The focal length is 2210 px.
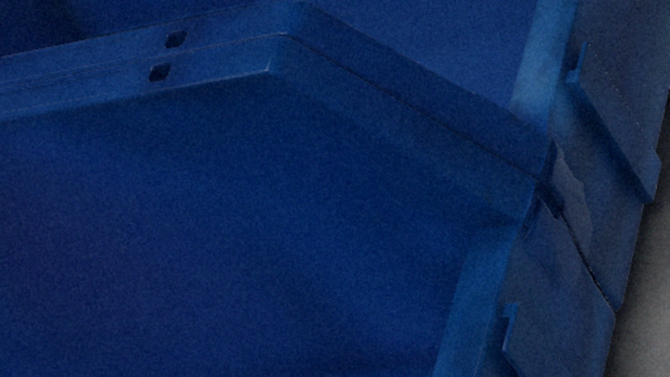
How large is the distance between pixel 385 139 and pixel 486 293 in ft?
0.13

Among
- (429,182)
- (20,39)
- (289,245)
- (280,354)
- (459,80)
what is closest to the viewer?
(429,182)

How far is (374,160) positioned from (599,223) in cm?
6.9

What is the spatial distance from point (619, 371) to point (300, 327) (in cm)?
8.1

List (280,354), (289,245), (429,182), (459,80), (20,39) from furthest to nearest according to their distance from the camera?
(20,39) → (459,80) → (280,354) → (289,245) → (429,182)

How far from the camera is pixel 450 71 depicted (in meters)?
0.62

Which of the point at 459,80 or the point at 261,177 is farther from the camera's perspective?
the point at 459,80

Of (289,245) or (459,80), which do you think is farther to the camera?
(459,80)

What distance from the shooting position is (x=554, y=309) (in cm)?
50.5

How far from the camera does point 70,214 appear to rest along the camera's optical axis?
0.54m

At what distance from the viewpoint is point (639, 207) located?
0.55m

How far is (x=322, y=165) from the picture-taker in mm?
496

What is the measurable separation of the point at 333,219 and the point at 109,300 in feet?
0.26

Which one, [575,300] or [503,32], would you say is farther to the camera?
[503,32]

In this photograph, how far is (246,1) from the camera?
0.70 metres

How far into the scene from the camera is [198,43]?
496mm

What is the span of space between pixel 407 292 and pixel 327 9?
0.552ft

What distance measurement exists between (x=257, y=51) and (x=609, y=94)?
9.8 centimetres

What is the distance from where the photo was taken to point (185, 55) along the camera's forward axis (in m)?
0.49

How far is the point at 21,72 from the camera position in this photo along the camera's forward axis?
52.6 cm

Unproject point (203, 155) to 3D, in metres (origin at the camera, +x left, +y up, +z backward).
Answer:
(0.030, 0.008, -0.505)

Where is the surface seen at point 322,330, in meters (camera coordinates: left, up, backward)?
(0.003, -0.035, -0.549)

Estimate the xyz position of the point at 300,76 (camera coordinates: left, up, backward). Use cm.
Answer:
(0.8, 2.4, -47.9)
